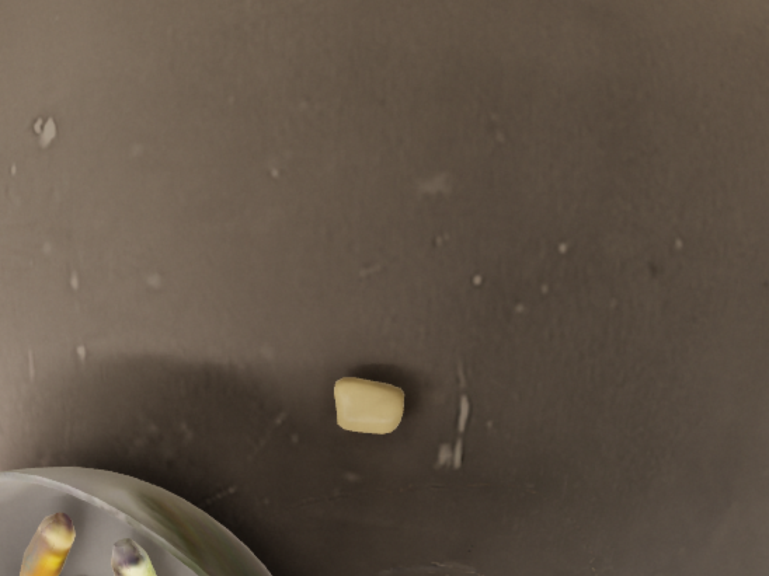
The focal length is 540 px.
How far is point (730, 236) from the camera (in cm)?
6.8
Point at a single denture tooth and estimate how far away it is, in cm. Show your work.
Location: (358, 405)
Edge pixels: (335, 401), (403, 410)
Size in pixels = sqrt((403 - 335)^2 + (410 - 401)^2) = 69 px
Real size: about 1.1 cm
Distance = focal length * real size / size in pixels = 540 * 1.1 / 69 = 8.6 cm
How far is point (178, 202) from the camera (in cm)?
9.2
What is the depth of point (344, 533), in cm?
9.4
